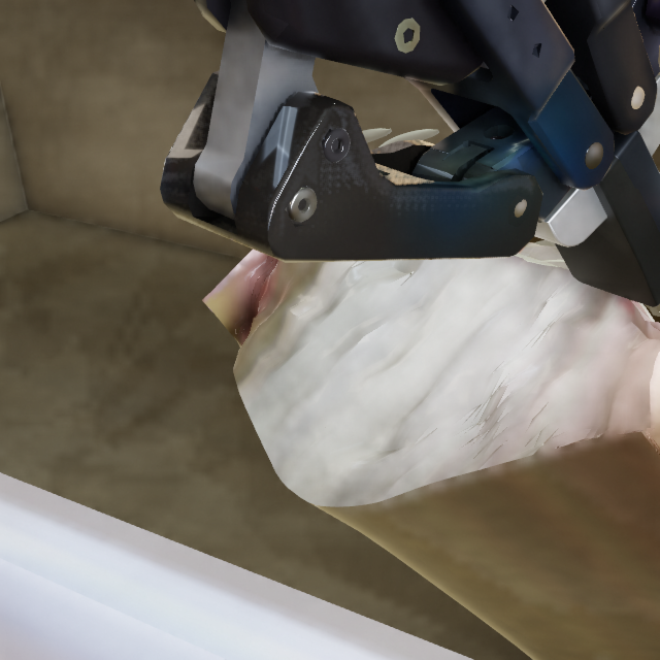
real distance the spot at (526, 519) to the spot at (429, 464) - 0.026m
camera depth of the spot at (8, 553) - 0.180m
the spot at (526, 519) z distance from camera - 0.348m
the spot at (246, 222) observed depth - 0.231m
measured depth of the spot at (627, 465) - 0.326m
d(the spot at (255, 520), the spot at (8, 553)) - 0.396m
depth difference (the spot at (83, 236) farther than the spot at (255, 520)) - 0.279m
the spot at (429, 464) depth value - 0.341m
